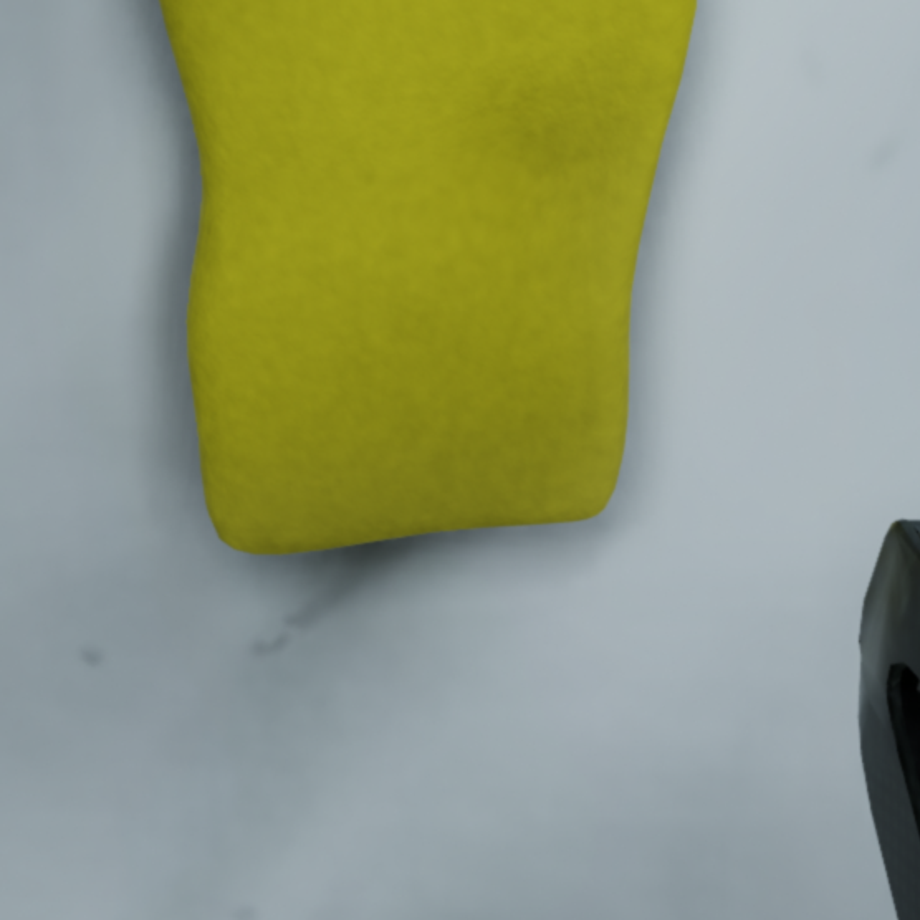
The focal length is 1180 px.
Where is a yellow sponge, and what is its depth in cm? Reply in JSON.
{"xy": [383, 106], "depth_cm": 13.7}
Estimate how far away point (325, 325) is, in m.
0.146
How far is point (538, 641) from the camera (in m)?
0.188
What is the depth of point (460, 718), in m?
0.193
